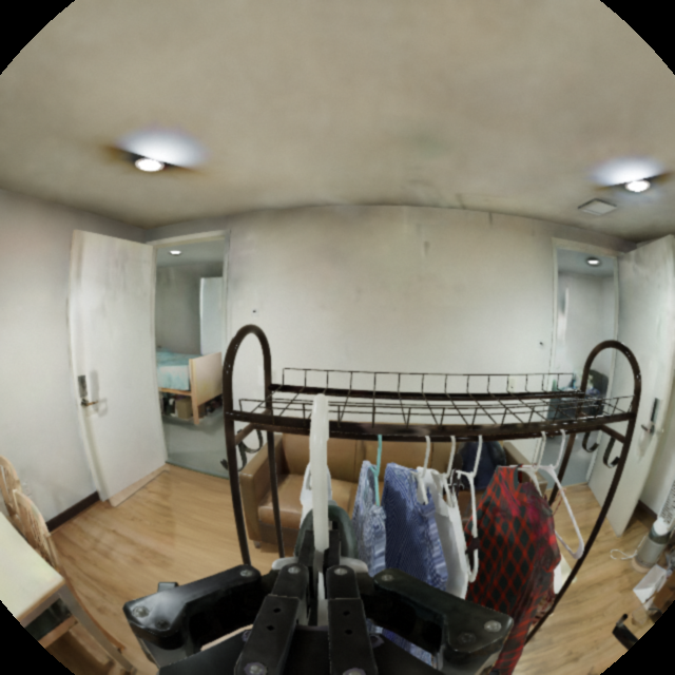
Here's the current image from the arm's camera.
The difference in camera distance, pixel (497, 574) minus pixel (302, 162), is -989 millimeters.
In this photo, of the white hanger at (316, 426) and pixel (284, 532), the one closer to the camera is the white hanger at (316, 426).
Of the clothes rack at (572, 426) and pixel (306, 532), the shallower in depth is pixel (306, 532).
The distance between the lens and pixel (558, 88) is 571 millimeters.
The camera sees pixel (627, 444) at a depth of 380 millimeters.
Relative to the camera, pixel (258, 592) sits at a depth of 82 millimeters.
